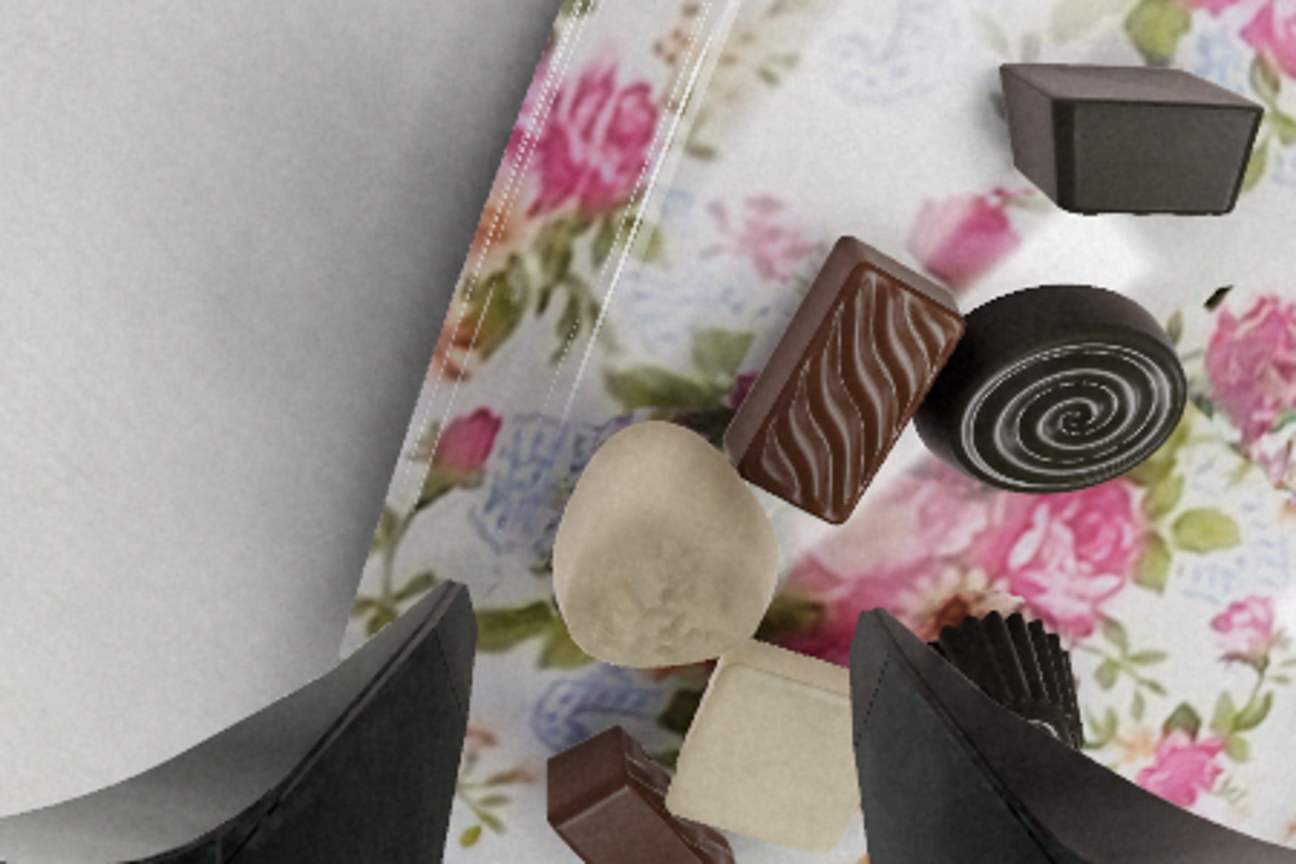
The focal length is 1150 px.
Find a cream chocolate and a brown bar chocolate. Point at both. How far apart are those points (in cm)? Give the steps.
Cream chocolate: pixel (623, 534), depth ≈ 14.4 cm
Brown bar chocolate: pixel (819, 419), depth ≈ 14.5 cm
Difference across the image ≈ 2.9 cm
Depth difference = 14.5 - 14.4 = 0.1 cm
Total distance = √(difference across the image² + depth difference²) = √(2.9² + 0.1²) = 2.9 cm
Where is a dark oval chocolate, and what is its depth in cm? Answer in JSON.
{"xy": [1003, 398], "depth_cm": 14.2}
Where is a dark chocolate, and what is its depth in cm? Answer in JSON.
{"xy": [1170, 154], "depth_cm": 12.0}
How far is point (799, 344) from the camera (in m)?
0.145
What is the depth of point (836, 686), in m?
0.161
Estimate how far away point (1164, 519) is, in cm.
16.4
